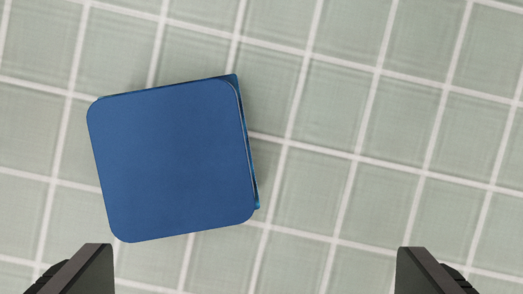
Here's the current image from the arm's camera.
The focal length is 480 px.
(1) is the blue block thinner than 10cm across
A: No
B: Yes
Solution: B
